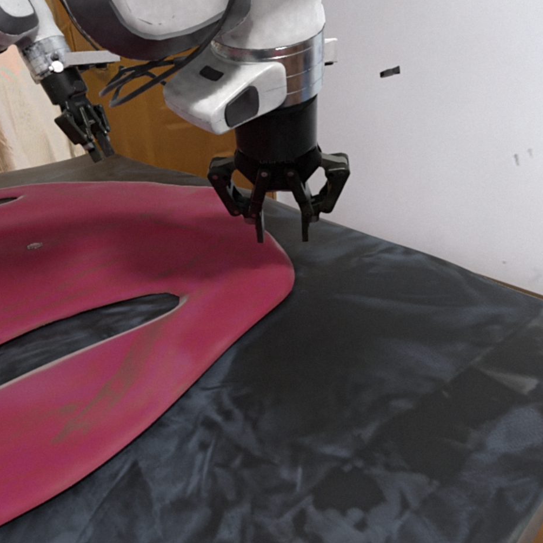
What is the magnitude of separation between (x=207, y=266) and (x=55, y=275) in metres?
0.192

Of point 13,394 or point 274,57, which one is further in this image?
point 13,394

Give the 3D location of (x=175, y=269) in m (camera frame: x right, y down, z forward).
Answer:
(-0.121, -0.002, 0.567)

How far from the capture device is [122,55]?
28.4 cm

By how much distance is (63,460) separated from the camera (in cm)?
31.3

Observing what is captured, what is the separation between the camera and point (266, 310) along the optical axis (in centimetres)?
47.6

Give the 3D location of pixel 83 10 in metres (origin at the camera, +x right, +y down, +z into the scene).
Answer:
(-0.107, -0.149, 0.255)

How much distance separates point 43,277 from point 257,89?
1.277ft

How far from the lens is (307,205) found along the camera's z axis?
45.7 centimetres

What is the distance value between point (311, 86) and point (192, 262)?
0.302m

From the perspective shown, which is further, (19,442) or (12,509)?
(19,442)

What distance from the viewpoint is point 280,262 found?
572 millimetres

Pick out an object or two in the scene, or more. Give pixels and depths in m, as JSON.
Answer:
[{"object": "pink garment", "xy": [37, 235], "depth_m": 0.694}]

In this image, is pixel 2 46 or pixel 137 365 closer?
pixel 137 365

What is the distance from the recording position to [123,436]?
33.0cm

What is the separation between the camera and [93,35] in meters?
0.270

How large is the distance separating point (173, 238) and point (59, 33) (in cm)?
49.2

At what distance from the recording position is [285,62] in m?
0.320
